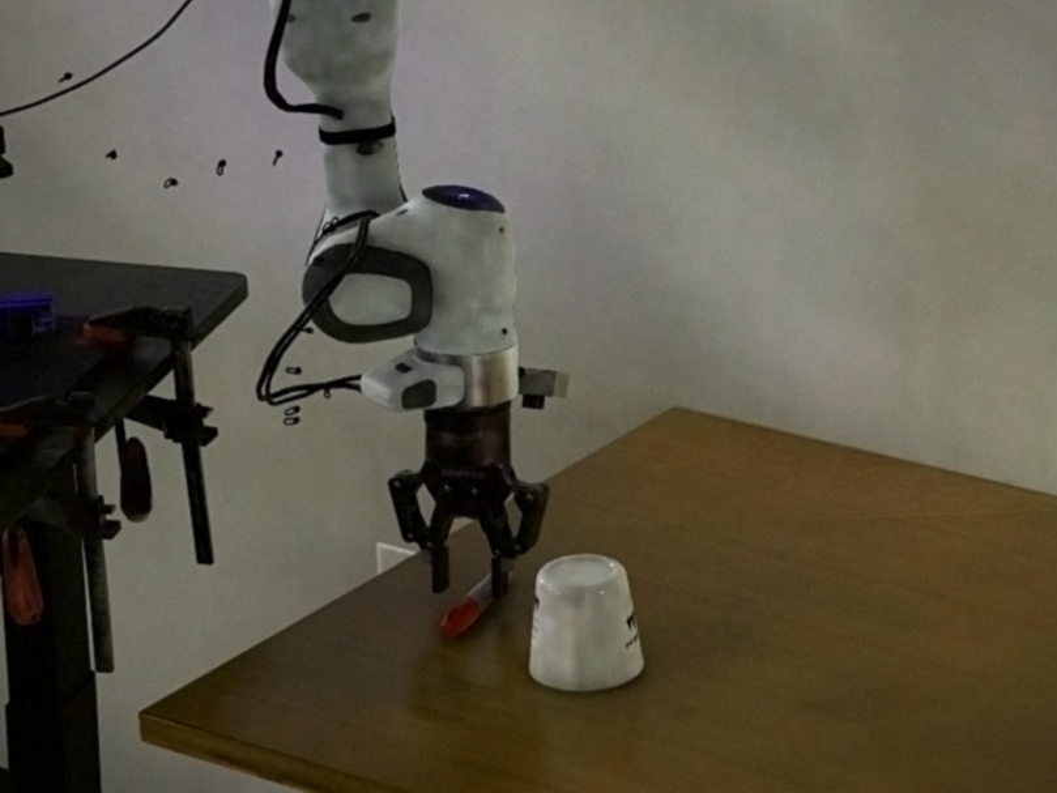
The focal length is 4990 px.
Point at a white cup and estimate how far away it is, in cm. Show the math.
Position in the image: (583, 617)
Opposite edges: (565, 556), (591, 690)
Size in the image = sqrt((591 - 565)^2 + (690 - 556)^2) = 136 px
Actual size ≈ 11.7 cm
Distance = focal length * actual size / size in the image = 4990 * 11.7 / 136 = 429.3 cm
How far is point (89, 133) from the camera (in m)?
5.058
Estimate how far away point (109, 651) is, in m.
4.263
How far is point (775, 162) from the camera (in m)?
4.542
